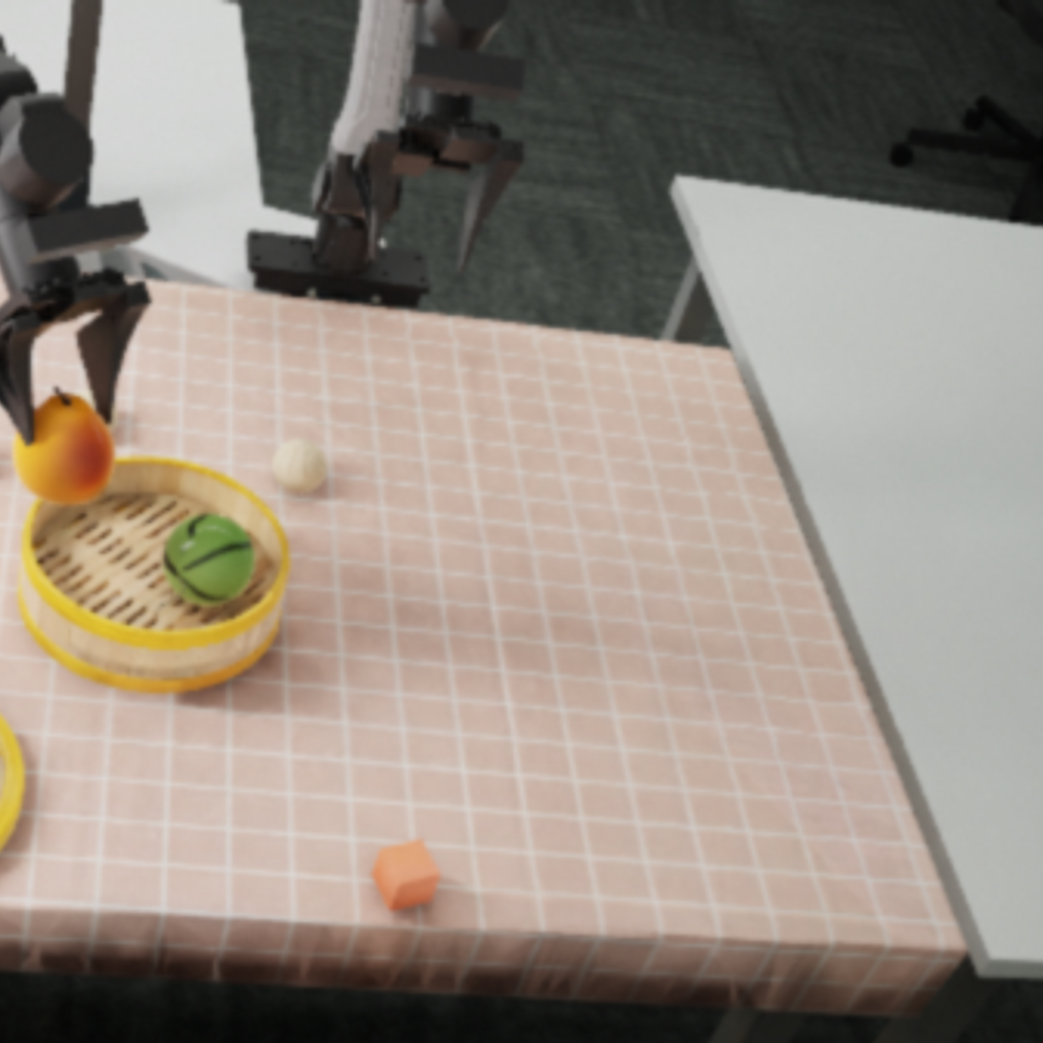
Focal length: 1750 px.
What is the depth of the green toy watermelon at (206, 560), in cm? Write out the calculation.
Actual size ≈ 7.4 cm
Edge pixels: (160, 560), (253, 560)
Size in pixels = 253 − 160 = 93 px
Depth = focal length × actual size ÷ size in pixels = 1750 × 7.4 ÷ 93 = 139.2 cm
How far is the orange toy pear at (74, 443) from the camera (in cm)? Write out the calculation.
Actual size ≈ 8.3 cm
Edge pixels: (31, 494), (98, 416)
Size in pixels = √((98 − 31)² + (494 − 416)²) = 103 px
Depth = focal length × actual size ÷ size in pixels = 1750 × 8.3 ÷ 103 = 141.0 cm
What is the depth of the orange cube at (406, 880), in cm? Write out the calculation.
Actual size ≈ 4.7 cm
Edge pixels: (398, 845), (413, 906)
Size in pixels = √((413 − 398)² + (906 − 845)²) = 63 px
Depth = focal length × actual size ÷ size in pixels = 1750 × 4.7 ÷ 63 = 130.6 cm
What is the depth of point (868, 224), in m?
2.259
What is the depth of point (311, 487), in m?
1.614
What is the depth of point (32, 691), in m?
1.378
